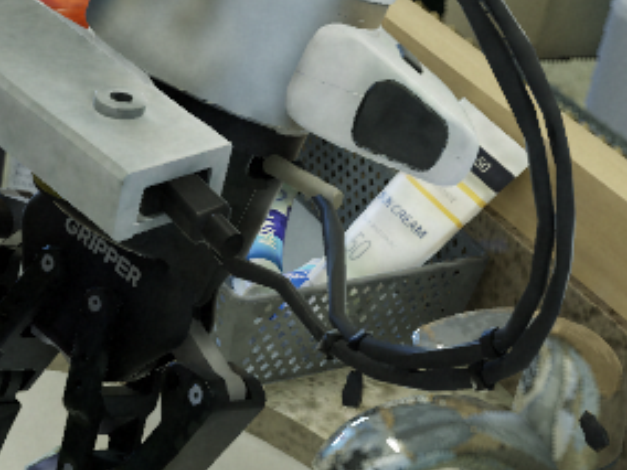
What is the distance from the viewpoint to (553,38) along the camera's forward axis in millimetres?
782

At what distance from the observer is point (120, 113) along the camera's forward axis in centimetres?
42.5

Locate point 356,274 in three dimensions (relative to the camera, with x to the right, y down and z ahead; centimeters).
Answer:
(2.1, 2.0, 79.0)

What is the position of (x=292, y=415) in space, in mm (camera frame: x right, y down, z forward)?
(-10, 86, 766)

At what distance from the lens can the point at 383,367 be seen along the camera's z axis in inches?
15.96

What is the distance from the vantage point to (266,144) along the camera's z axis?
0.501 meters

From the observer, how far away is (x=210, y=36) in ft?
1.559

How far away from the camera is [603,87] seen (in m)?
0.756

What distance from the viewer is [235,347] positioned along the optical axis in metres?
0.752

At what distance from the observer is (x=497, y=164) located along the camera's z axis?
78.8 cm

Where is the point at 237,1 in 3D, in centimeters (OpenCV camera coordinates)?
(-2.2, -6.9, 47.2)

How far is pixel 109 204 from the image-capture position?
0.410m
